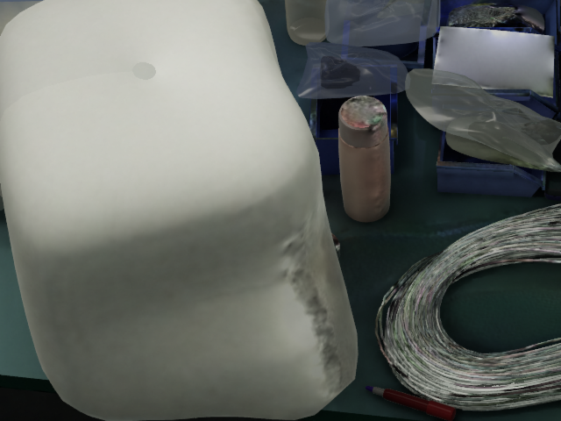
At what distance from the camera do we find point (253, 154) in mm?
2401

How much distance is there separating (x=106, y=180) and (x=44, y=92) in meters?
0.168

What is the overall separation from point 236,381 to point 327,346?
12.2 centimetres

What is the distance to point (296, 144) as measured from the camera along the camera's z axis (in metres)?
2.432

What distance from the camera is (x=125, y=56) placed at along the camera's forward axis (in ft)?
8.273

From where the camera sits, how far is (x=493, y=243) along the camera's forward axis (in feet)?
9.192

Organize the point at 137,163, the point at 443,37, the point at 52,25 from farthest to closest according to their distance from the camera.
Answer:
1. the point at 443,37
2. the point at 52,25
3. the point at 137,163

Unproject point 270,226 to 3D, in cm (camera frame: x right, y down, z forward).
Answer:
(-1.2, 1.9, 242.3)

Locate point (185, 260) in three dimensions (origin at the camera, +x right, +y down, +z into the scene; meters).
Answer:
(-0.114, 0.059, 2.434)

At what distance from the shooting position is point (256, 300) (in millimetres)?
2516

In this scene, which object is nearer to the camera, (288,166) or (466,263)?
(288,166)

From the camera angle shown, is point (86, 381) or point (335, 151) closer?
point (86, 381)

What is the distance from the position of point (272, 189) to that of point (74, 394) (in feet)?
1.316

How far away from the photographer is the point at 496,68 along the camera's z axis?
2.964m

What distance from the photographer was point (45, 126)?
96.50 inches

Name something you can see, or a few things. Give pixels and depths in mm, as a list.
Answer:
- red marker [422,406]: 2655 mm
- brownish-pink bottle [366,204]: 2851 mm

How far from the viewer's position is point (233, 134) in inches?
95.09

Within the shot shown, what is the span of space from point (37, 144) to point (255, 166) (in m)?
0.266
